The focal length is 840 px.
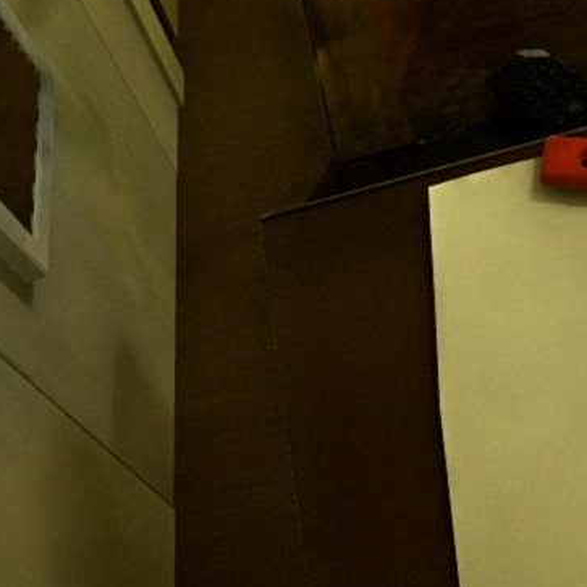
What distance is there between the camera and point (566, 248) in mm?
324

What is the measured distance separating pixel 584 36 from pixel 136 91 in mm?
1134

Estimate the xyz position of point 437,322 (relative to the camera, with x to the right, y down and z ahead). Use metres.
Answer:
(0.054, 0.010, 0.321)

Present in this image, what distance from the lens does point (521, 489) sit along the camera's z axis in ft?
0.94

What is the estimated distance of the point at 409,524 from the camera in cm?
29.2

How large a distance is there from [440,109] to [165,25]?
1594 mm

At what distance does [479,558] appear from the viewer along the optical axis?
0.28m

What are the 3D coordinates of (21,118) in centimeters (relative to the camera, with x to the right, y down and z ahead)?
(-35.5, -22.9, 107.3)

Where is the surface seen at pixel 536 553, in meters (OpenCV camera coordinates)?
(0.076, 0.081, 0.275)

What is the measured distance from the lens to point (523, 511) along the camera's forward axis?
0.28m

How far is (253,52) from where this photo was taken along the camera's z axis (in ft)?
6.54

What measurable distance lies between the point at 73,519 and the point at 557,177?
91.9 centimetres

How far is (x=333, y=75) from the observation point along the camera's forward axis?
774 mm

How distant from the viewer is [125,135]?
155.6 centimetres

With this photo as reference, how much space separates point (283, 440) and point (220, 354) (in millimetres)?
218

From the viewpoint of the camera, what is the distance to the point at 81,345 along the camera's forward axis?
1208 mm
